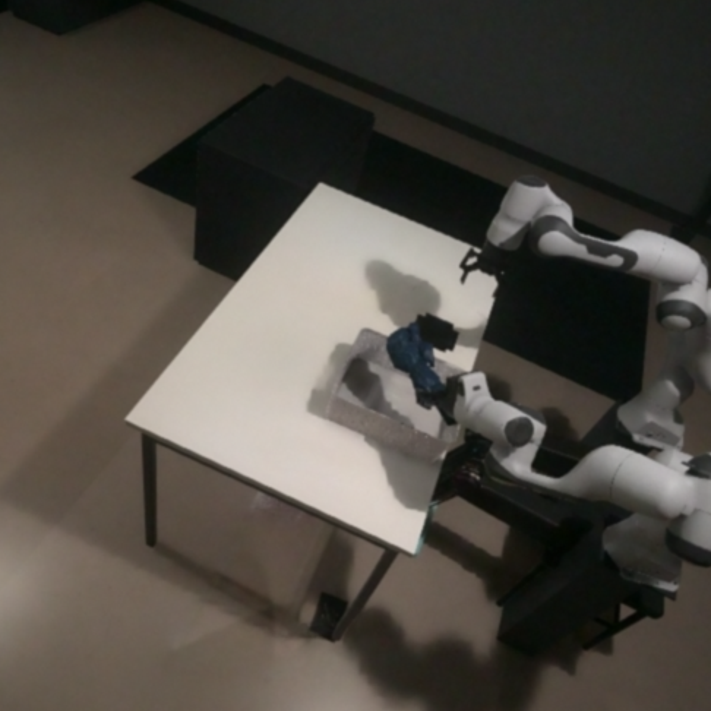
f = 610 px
**Question:** The spot at (57, 682) — depth, in centimetres? Tell me briefly.
**Answer:** Roughly 179 cm from the viewpoint.

**Question:** Estimate the camera's range to the spot at (139, 356). (Unit: centimetres) Tell me briefly.
**Answer:** Around 262 cm.

**Question:** how far is the spot at (139, 356) from the spot at (600, 681) in real life
(Unit: centimetres) Tell me briefly.
**Answer:** I get 218 cm.

**Question:** Find out if the spot at (205, 534) is farther than 300 cm from the camera
Yes or no?
**Answer:** No

**Question:** Tell me how far into the scene the spot at (600, 681) sits, measured from the camera. (Unit: centimetres) Tell me briefly.
**Answer:** I'd say 217 cm.

